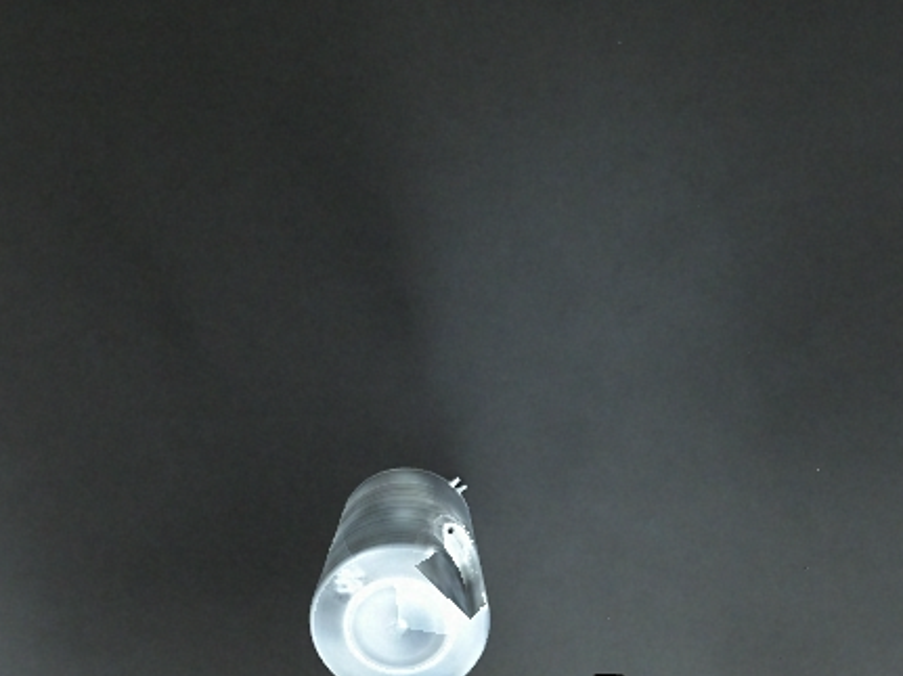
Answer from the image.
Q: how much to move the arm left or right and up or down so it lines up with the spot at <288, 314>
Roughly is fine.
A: 2 inches to the left, then 4 inches up
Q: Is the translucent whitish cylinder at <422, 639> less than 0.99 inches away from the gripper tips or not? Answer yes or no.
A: Yes
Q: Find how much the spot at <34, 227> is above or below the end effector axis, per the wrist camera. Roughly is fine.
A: 5 inches up
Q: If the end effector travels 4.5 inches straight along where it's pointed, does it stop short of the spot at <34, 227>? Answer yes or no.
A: No
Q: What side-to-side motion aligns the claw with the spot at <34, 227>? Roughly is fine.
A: 6 inches to the left
